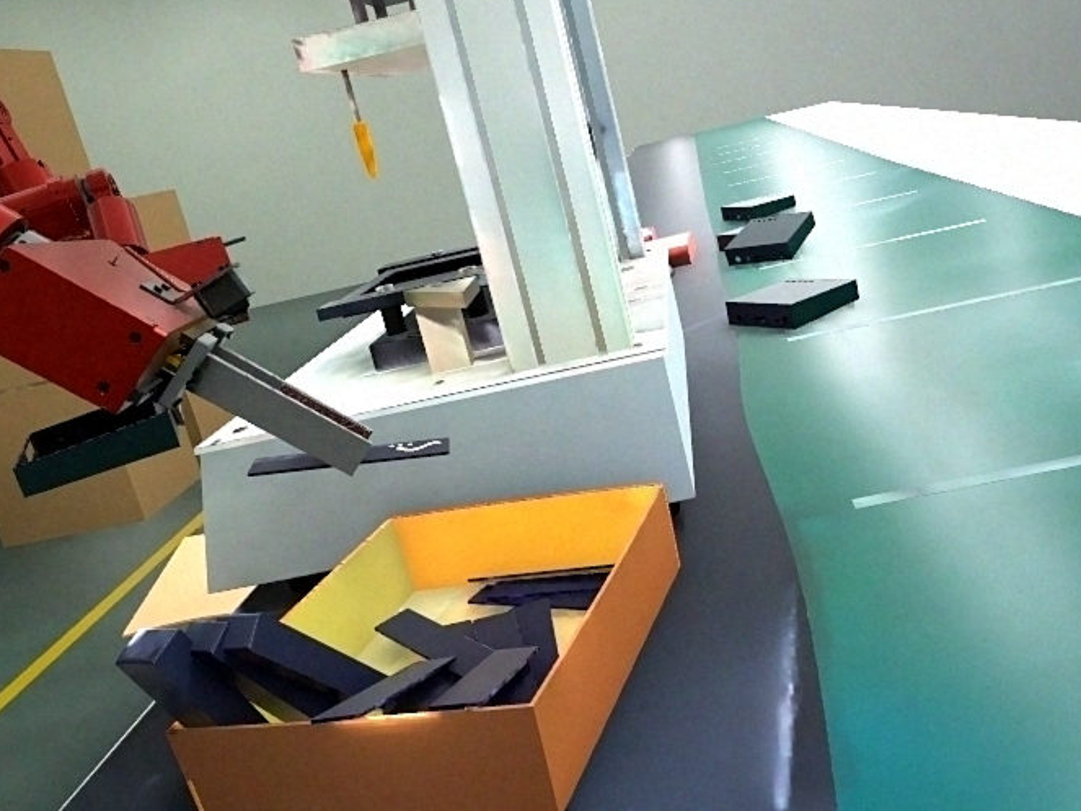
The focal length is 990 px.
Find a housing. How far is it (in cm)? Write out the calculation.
Pixel: (786, 234)
Endpoints: (727, 244), (808, 234)
Apparent size = √((808 - 727)² + (244 - 234)²) = 82 px
True size ≈ 12.4 cm
Depth = focal length × true size / apparent size = 990 × 12.4 / 82 = 149.7 cm
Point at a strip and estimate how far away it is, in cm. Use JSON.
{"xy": [478, 684], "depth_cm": 43.1}
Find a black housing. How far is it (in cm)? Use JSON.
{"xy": [72, 452], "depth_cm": 71.0}
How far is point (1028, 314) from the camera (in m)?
0.94
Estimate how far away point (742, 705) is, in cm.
45.3
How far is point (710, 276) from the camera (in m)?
1.48
